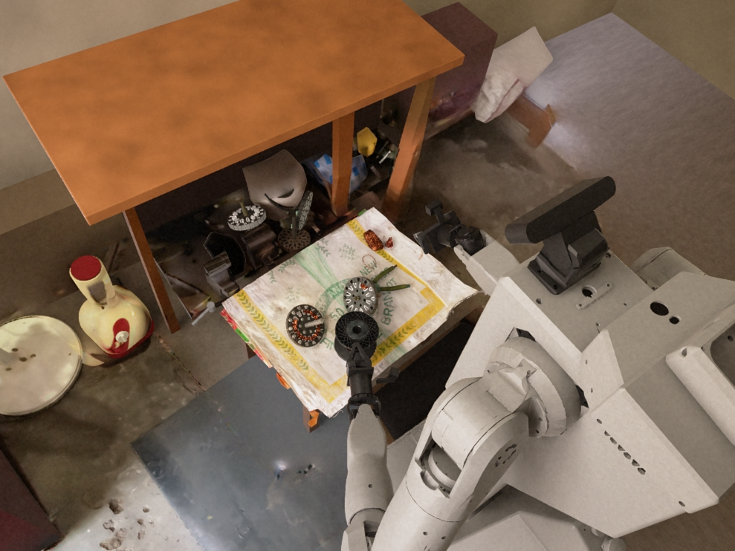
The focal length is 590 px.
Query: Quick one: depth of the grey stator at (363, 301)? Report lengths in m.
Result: Maybe 1.71 m.
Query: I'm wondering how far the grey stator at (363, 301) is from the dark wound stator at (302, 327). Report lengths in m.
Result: Looks like 0.19 m.
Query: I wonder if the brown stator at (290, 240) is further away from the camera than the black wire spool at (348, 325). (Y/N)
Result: Y
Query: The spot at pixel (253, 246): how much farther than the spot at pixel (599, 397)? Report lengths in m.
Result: 1.11 m behind.
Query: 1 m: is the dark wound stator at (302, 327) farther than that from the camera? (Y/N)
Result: Y
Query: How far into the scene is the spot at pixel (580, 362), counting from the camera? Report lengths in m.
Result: Maybe 0.80 m.
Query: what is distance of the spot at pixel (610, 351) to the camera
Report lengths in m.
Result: Roughly 0.72 m.
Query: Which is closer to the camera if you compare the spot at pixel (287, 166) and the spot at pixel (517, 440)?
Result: The spot at pixel (517, 440) is in front.
